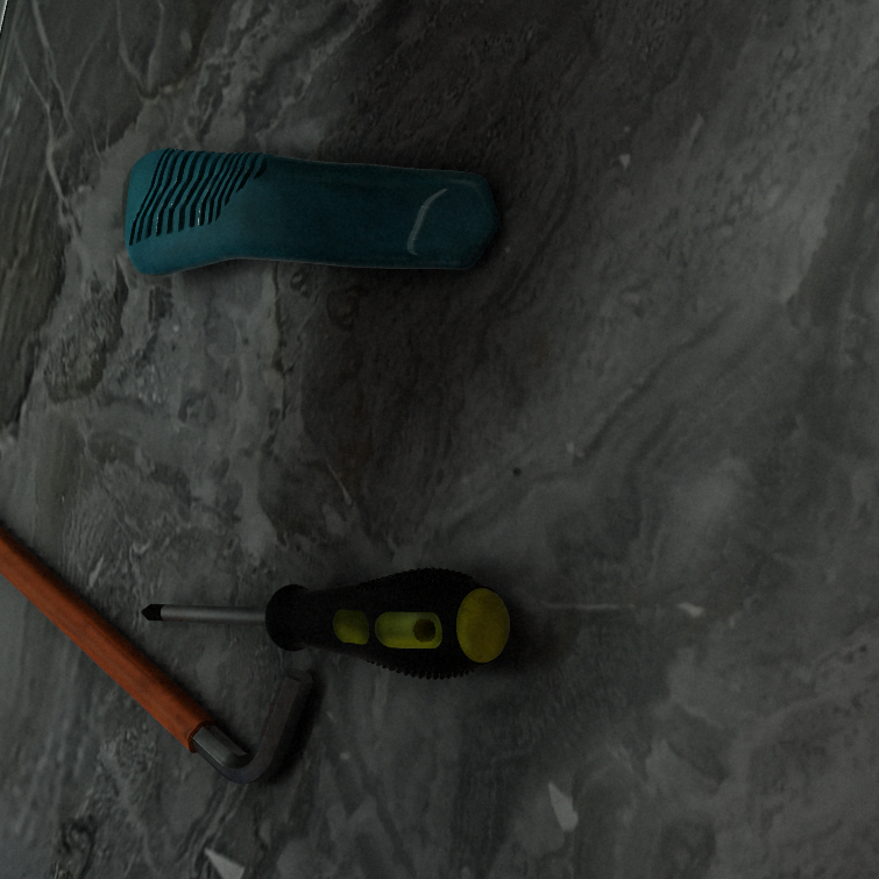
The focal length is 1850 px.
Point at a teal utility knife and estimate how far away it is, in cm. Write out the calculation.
Position in the image: (349, 201)
Edges: (308, 159), (311, 262)
Apparent span = sqrt((311 - 308)**2 + (262 - 159)**2) = 103 px
Real span ~ 2.9 cm
Depth = focal length * real span / apparent span = 1850 * 2.9 / 103 = 52.1 cm
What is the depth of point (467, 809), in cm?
47.7
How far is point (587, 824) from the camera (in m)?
0.449
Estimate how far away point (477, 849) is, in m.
0.474
